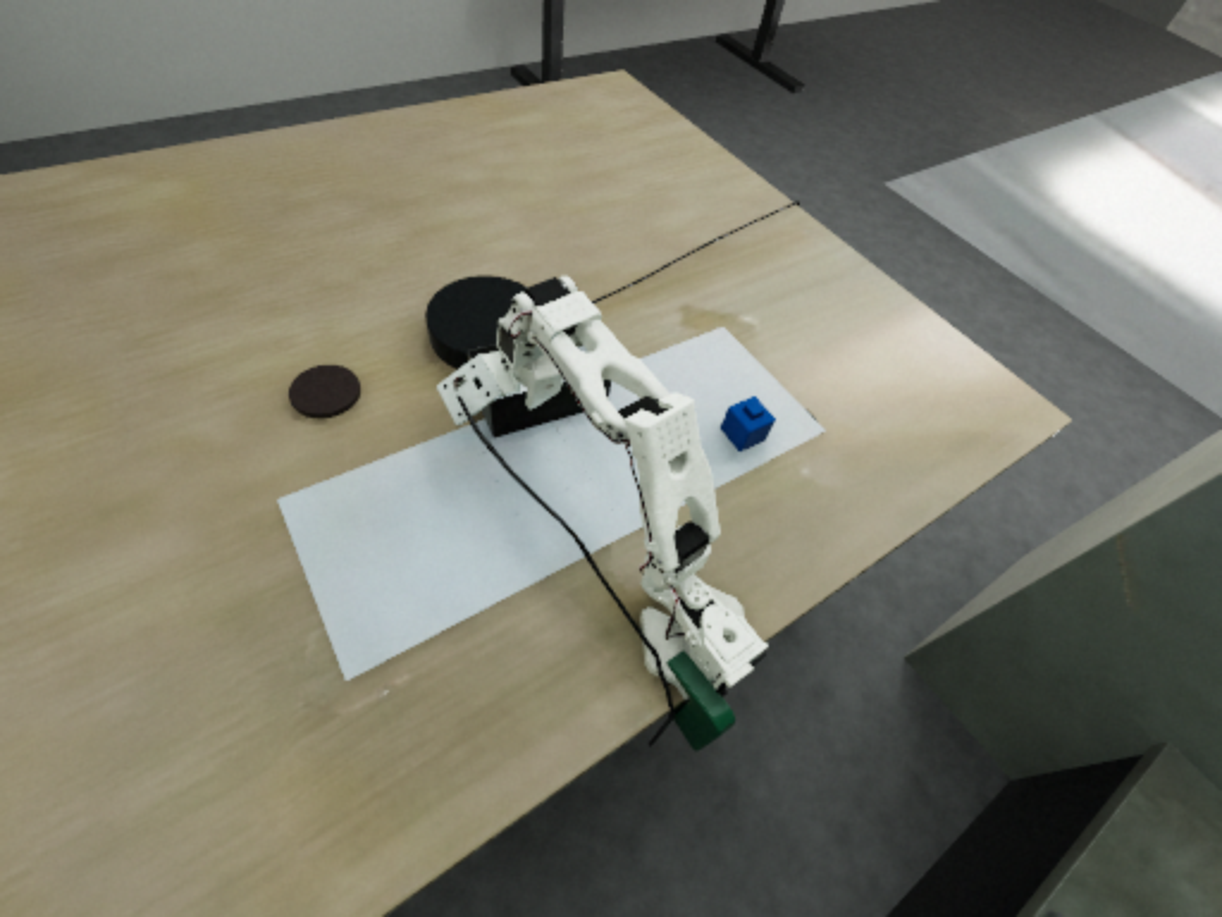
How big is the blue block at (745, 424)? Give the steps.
Actual span: about 5.8 cm
Opposite edges: (728, 439), (765, 408)
Span in the image = sqrt((765 - 728)^2 + (439 - 408)^2) = 48 px
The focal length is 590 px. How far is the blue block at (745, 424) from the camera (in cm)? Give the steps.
Distance = focal length * actual span / span in the image = 590 * 5.8 / 48 = 71.3 cm
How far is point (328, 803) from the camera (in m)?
0.465
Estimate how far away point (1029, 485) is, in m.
1.723
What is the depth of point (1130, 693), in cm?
95.6
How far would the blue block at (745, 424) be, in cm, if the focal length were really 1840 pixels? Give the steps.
Distance = focal length * actual span / span in the image = 1840 * 5.8 / 48 = 222.3 cm
